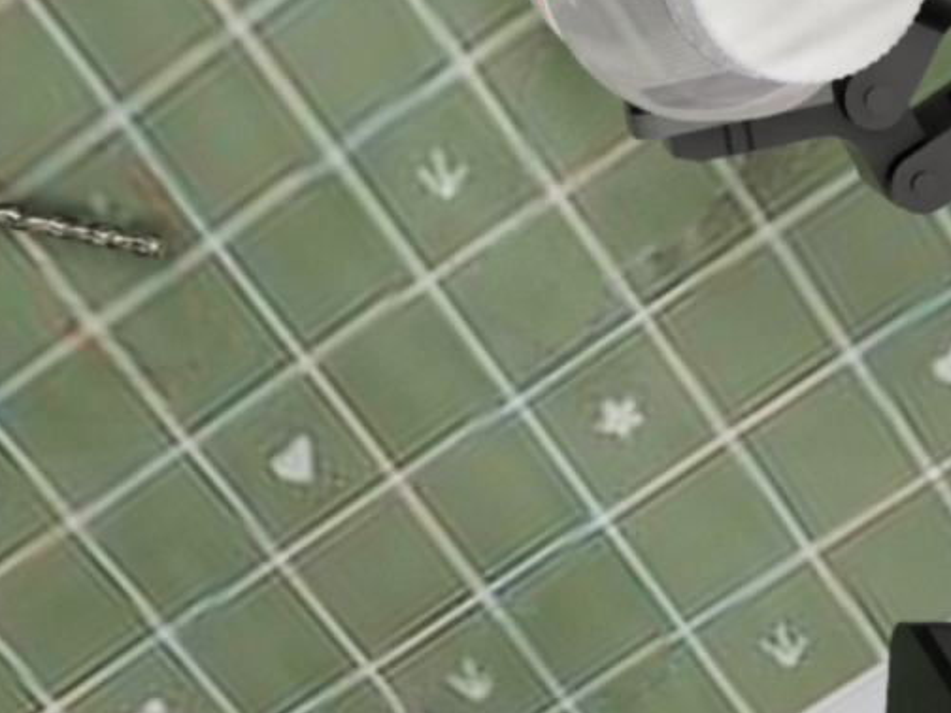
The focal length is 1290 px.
**Question:** How far is point 416,393 from the end effector fingertips (cm)? Reply in plain English.
**Answer:** 29.4 cm.

